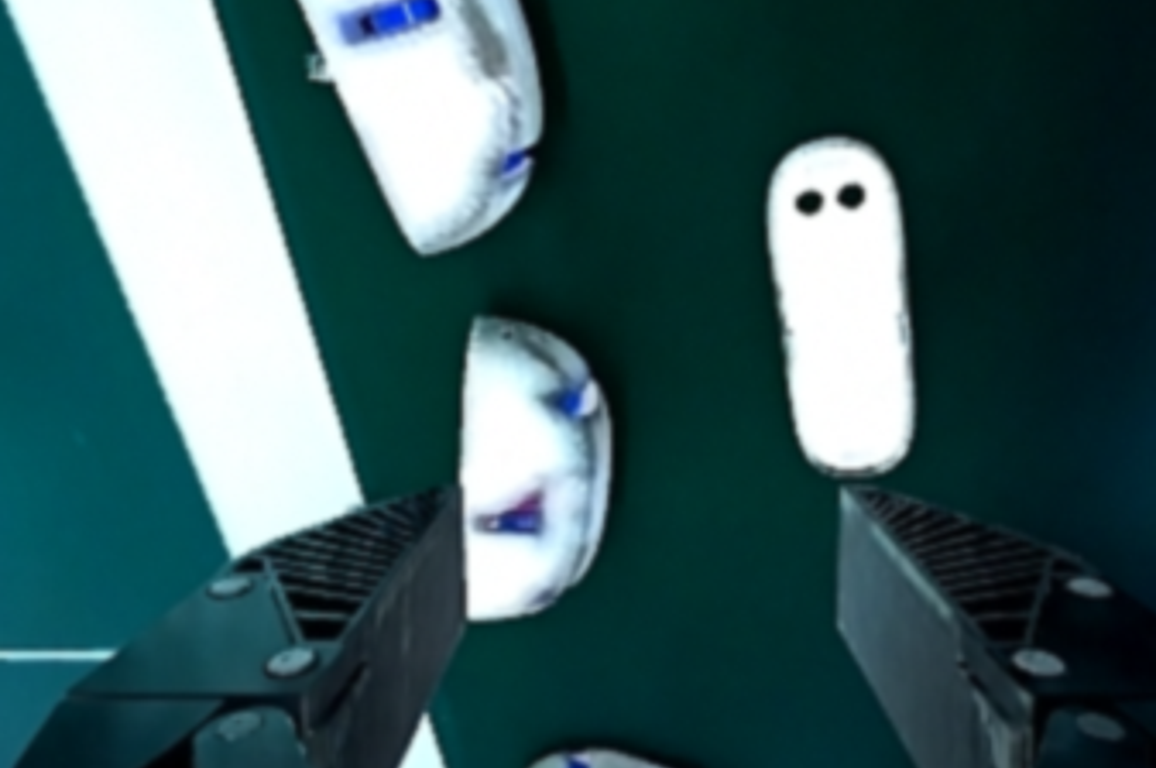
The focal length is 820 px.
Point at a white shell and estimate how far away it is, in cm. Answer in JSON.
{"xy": [550, 409], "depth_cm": 20.6}
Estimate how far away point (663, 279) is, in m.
0.216
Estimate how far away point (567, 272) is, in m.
0.217
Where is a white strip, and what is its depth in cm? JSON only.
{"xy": [114, 22], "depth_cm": 19.9}
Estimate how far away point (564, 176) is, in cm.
20.5
